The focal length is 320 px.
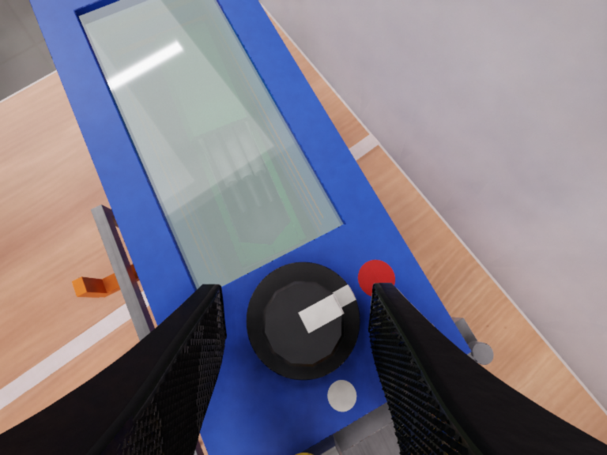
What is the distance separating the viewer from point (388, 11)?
0.575 ft

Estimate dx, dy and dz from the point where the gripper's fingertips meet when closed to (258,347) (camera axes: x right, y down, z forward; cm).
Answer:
(-1.4, 1.5, 0.4)

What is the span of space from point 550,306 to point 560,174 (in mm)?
105

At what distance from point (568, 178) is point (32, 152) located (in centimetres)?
37.0

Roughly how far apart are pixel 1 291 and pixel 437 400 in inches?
12.16

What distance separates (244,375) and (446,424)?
0.075m

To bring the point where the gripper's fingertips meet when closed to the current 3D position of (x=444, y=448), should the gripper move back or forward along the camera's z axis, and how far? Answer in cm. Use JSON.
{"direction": "back", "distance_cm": 5.2}

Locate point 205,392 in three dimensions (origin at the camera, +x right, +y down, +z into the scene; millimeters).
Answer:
(-27, 45, 86)

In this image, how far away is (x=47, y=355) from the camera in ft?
0.740

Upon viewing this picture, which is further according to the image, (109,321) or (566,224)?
(109,321)

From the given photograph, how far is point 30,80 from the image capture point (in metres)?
1.136

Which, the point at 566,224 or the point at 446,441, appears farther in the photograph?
the point at 566,224

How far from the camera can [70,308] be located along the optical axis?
233 millimetres

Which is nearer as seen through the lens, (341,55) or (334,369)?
(334,369)

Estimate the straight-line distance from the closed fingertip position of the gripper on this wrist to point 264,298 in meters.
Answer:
0.015

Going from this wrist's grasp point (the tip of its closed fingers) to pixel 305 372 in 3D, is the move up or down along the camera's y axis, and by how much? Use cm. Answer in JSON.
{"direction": "down", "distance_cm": 2.3}

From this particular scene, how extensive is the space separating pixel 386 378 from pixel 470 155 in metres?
0.150

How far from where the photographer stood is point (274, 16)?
29.5 cm

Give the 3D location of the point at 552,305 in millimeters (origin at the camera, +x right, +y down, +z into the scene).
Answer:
(160, 50, 202)

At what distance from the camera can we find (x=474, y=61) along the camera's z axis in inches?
5.85

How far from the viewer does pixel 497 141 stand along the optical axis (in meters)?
0.164

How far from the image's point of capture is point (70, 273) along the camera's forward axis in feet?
0.786

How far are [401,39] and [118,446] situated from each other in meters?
0.210

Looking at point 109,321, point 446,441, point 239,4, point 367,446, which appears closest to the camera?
point 446,441

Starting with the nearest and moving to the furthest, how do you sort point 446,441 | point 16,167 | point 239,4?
point 446,441 → point 239,4 → point 16,167

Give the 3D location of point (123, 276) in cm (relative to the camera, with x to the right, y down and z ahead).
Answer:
(-8.7, 2.4, 15.3)

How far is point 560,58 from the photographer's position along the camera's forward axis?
118 millimetres
